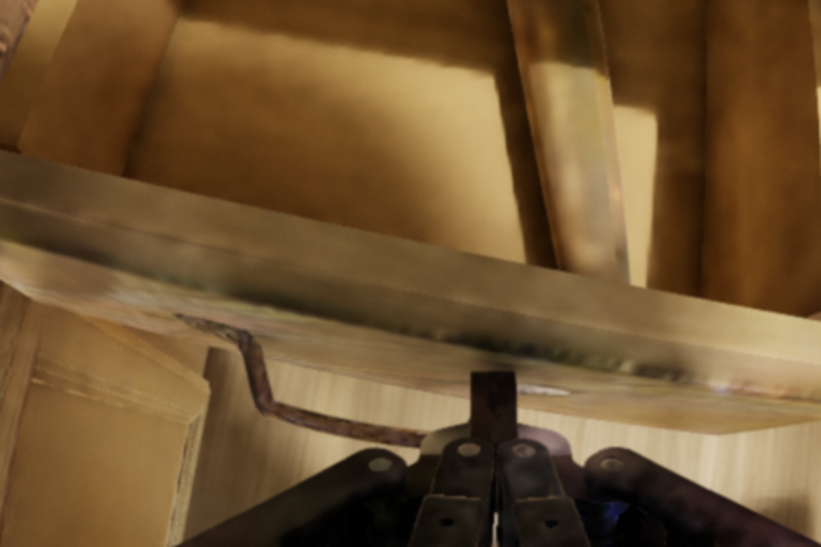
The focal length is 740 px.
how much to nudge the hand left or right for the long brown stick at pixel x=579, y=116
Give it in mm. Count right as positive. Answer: +32
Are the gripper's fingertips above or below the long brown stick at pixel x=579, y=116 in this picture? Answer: below
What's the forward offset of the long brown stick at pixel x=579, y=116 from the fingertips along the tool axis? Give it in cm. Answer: 8.3
